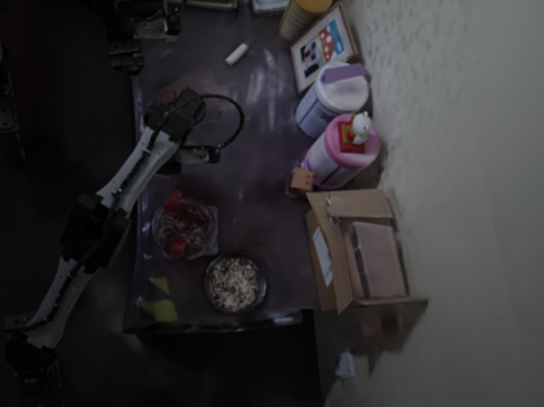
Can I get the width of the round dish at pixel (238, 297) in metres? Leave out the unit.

0.14

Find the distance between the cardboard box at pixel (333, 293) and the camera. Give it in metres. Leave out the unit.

1.30

